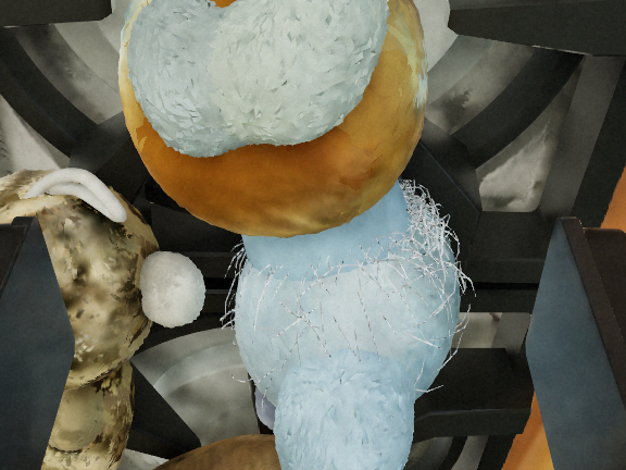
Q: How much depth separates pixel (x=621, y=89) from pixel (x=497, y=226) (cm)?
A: about 4 cm
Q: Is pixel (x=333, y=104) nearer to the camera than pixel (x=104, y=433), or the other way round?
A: pixel (x=333, y=104)
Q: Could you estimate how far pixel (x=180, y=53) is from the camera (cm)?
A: about 10 cm
